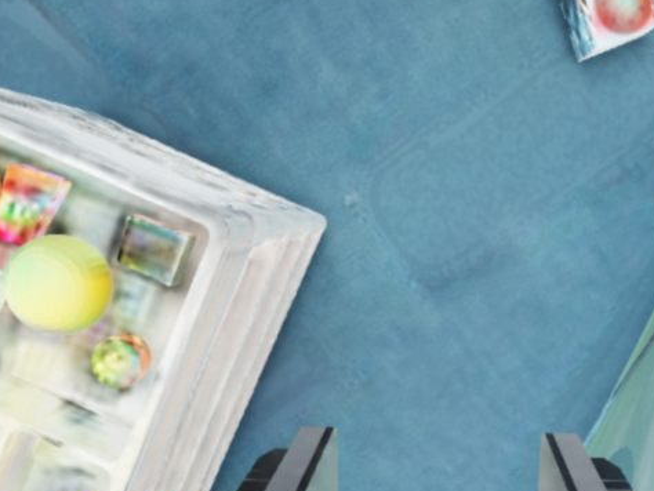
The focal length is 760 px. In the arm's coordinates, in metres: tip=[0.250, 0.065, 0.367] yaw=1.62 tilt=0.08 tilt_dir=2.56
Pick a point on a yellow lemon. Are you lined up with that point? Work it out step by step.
Yellow lemon: at (58, 284)
Where the gripper would land: (417, 289)
Error right in the image ≈ -0.118 m
Error up in the image ≈ 0.028 m
Image right, in the arm's axes = (cos(yaw), sin(yaw)) = (cos(1.62), sin(1.62)) = (-0.049, 0.999)
Image up, in the arm's axes = (-sin(yaw), cos(yaw)) = (-0.999, -0.049)
Move = error right · image right + error up · image up = -0.118 · (-0.049, 0.999) + 0.028 · (-0.999, -0.049) = (-0.022, -0.119) m
Target = tip + move = (0.250, 0.065) + (-0.022, -0.119) = (0.228, -0.054) m
Length of the move = √((-0.022)² + (-0.119)²) = 0.121 m
Lined up (within 0.02 m)? 0.121 ≥ 0.02, so no
